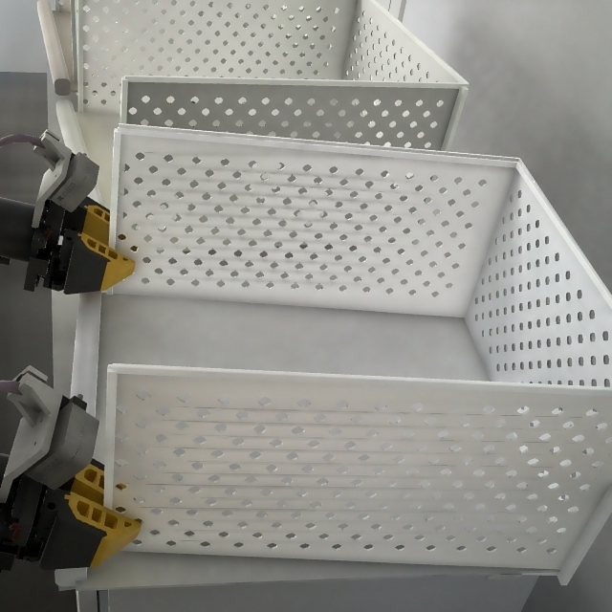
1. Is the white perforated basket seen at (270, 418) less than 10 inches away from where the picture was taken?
No.
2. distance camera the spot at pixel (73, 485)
Approximately 23.3 inches.
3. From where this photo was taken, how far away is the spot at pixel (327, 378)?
Approximately 20.8 inches.
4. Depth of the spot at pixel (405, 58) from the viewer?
Approximately 41.8 inches.
